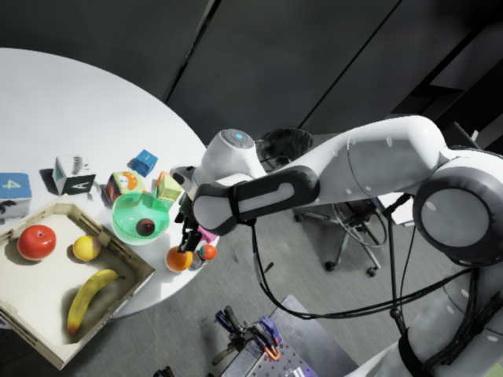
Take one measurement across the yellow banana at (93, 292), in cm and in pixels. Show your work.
Actual size ≈ 14.9 cm
Endpoints: (67, 321), (113, 271)
Apparent size = √((113 - 67)² + (321 - 271)²) = 68 px
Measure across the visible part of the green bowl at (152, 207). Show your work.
Actual size ≈ 15.5 cm
Endpoints: (111, 218), (169, 218)
Apparent size = 169 - 111 = 58 px
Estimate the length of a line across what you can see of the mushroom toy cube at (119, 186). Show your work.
Actual size ≈ 10.6 cm
Endpoints: (105, 193), (139, 177)
Apparent size = √((139 - 105)² + (193 - 177)²) = 38 px
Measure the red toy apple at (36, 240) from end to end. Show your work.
Actual size ≈ 7.8 cm
Endpoints: (36, 224), (36, 259)
Apparent size = 259 - 224 = 35 px
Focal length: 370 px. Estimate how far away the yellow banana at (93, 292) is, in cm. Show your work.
Distance from the camera = focal length · actual size / apparent size = 370 · 14.9 / 68 = 81.1 cm
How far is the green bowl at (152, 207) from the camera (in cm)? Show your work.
Distance from the camera = focal length · actual size / apparent size = 370 · 15.5 / 58 = 98.9 cm
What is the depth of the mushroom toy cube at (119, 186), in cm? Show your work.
Distance from the camera = focal length · actual size / apparent size = 370 · 10.6 / 38 = 103.2 cm
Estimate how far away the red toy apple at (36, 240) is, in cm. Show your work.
Distance from the camera = focal length · actual size / apparent size = 370 · 7.8 / 35 = 82.5 cm
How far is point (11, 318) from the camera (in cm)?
72.3
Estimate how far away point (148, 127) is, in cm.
133.9
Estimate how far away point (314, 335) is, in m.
1.05
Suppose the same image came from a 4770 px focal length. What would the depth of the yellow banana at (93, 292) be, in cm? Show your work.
Distance from the camera = focal length · actual size / apparent size = 4770 · 14.9 / 68 = 1045.2 cm
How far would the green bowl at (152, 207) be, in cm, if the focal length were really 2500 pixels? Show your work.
Distance from the camera = focal length · actual size / apparent size = 2500 · 15.5 / 58 = 668.1 cm
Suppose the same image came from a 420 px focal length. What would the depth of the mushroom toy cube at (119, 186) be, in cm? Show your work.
Distance from the camera = focal length · actual size / apparent size = 420 · 10.6 / 38 = 117.2 cm
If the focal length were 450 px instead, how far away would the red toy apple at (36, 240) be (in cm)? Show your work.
Distance from the camera = focal length · actual size / apparent size = 450 · 7.8 / 35 = 100.3 cm
